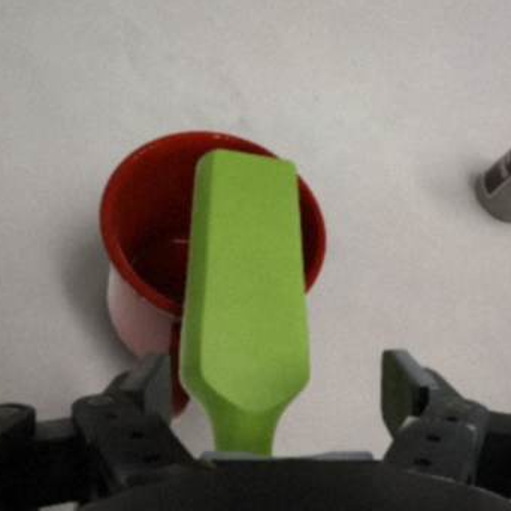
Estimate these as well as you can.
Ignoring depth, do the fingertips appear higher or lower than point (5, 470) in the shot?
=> higher
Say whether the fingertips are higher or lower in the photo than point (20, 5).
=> lower
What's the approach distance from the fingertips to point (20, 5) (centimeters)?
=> 20.9 centimeters
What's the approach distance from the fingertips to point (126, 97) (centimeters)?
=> 19.0 centimeters
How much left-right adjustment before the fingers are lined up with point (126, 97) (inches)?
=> 3.7 inches left
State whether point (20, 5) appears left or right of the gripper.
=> left
